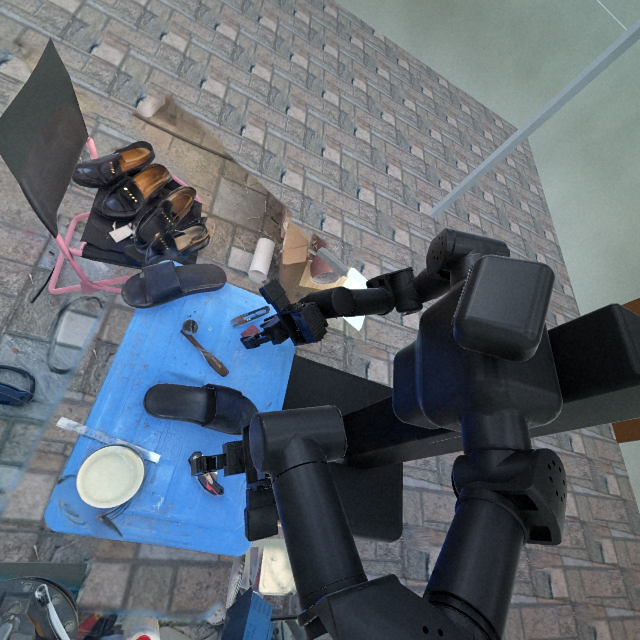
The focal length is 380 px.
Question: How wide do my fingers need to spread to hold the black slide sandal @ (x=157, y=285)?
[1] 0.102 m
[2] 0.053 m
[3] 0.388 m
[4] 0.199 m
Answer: [1] 0.102 m

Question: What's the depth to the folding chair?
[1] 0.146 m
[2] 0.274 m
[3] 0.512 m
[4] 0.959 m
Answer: [4] 0.959 m

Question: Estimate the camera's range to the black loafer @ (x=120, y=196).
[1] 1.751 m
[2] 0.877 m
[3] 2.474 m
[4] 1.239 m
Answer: [4] 1.239 m

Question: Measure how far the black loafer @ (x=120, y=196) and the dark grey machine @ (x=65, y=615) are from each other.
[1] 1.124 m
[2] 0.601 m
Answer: [1] 1.124 m

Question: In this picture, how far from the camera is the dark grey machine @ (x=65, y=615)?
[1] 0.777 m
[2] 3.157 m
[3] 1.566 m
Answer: [1] 0.777 m

